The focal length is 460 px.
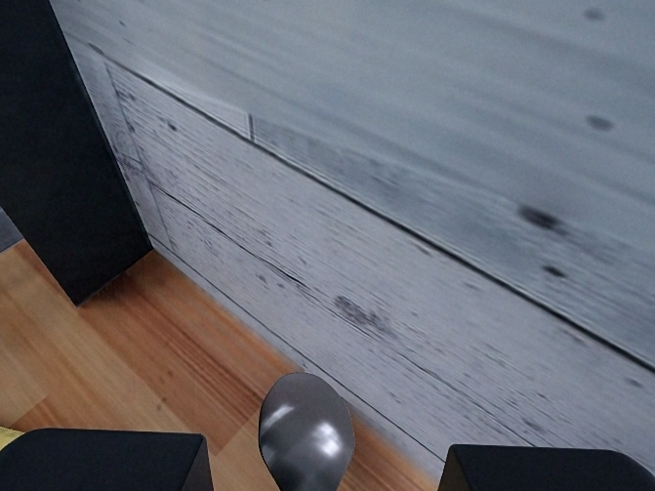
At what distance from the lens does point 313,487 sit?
5.47 inches

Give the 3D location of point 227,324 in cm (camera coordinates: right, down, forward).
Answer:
(-4.8, 3.8, 22.0)

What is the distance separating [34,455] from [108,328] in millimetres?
191

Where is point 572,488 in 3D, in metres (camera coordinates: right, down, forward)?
(0.023, 0.022, 0.042)

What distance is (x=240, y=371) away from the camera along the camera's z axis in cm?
20.5

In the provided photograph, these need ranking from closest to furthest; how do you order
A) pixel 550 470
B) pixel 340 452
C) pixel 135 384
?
1. pixel 550 470
2. pixel 340 452
3. pixel 135 384

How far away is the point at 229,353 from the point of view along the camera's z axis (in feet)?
0.689

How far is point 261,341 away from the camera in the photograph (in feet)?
0.704

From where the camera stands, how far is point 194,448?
0.045 meters

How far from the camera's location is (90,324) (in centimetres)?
21.7

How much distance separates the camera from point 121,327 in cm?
21.7

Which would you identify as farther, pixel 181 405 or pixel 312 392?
pixel 181 405

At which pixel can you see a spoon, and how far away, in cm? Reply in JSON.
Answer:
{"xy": [304, 465], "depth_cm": 14.1}

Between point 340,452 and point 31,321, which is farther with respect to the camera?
point 31,321

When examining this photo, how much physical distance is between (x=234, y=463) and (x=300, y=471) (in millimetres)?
53

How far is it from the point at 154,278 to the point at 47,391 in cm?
6.8

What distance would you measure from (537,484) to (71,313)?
0.229 m

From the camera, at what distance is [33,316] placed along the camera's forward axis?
0.219m
